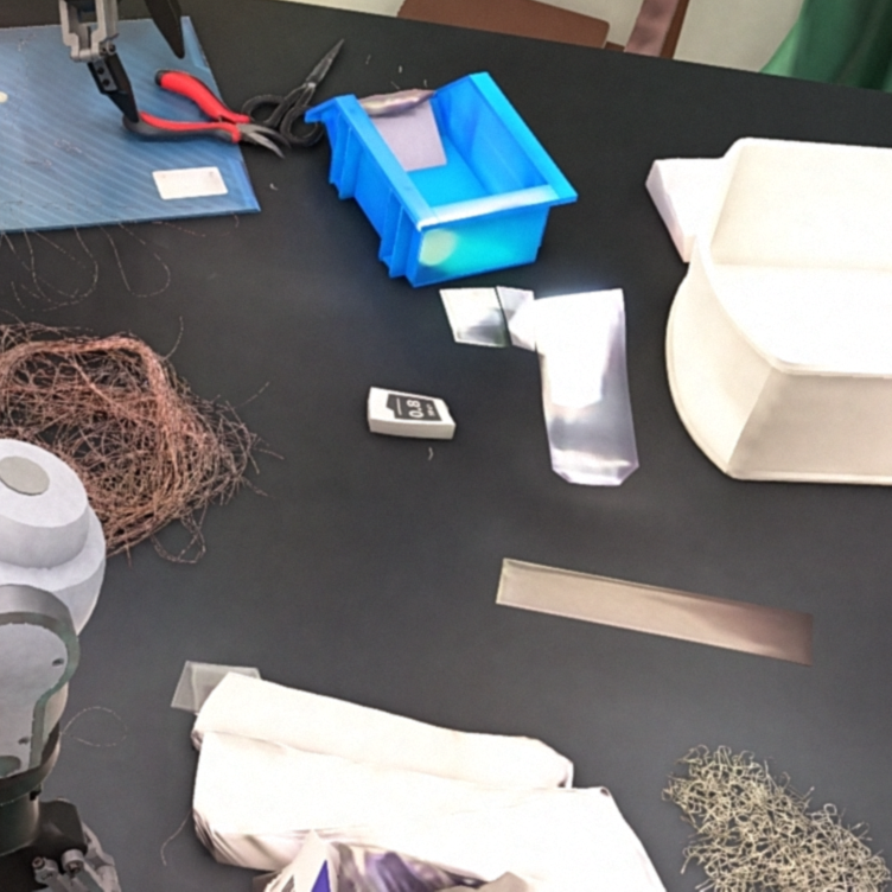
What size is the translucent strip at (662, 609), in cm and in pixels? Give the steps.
Actual size ≈ 20.5 cm
Edge pixels: (500, 577), (812, 640)
Size in pixels = √((812 − 500)² + (640 − 577)²) = 318 px
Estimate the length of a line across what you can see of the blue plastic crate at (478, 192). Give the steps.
Actual size ≈ 13.6 cm
Edge pixels: (368, 219), (523, 121)
Size in pixels = √((523 − 368)² + (219 − 121)²) = 183 px
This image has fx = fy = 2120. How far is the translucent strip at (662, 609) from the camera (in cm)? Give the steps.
Depth = focal length × actual size / size in pixels = 2120 × 20.5 / 318 = 136.7 cm
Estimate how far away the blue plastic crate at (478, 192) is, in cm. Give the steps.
Depth = focal length × actual size / size in pixels = 2120 × 13.6 / 183 = 157.6 cm
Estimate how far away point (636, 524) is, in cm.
141.7
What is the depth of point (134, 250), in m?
1.519
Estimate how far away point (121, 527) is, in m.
1.330
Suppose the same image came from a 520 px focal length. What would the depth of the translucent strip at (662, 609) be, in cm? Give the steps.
Depth = focal length × actual size / size in pixels = 520 × 20.5 / 318 = 33.5 cm
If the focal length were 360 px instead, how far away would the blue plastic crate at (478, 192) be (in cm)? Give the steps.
Depth = focal length × actual size / size in pixels = 360 × 13.6 / 183 = 26.8 cm
